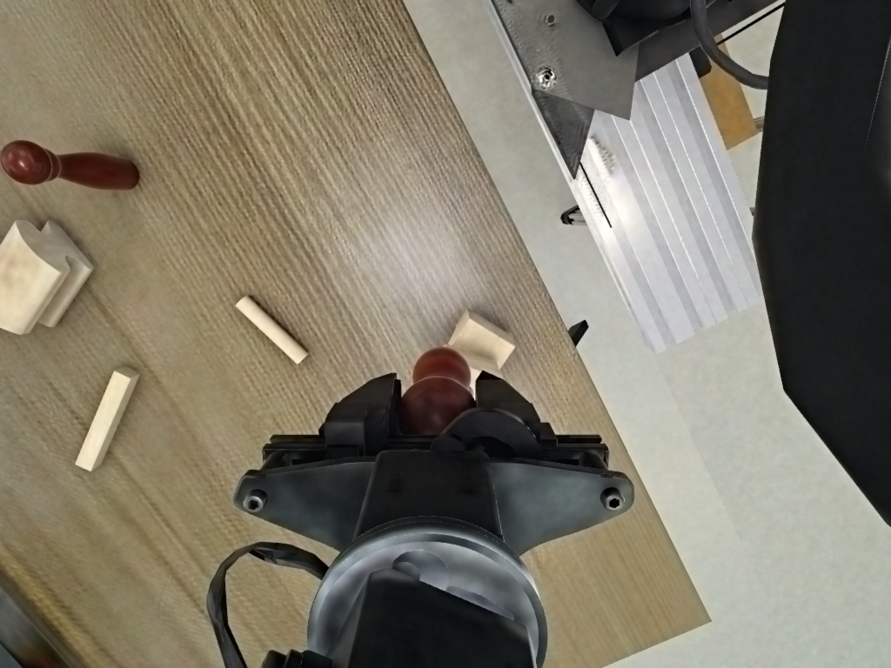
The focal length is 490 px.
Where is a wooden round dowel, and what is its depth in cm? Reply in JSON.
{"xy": [276, 335], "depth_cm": 28.5}
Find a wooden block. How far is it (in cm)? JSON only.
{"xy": [39, 282], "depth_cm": 25.8}
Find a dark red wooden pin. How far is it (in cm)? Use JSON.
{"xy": [36, 166], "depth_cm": 20.4}
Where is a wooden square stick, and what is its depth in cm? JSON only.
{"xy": [123, 375], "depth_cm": 28.9}
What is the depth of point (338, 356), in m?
0.297
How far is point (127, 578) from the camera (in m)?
0.334
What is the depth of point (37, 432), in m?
0.308
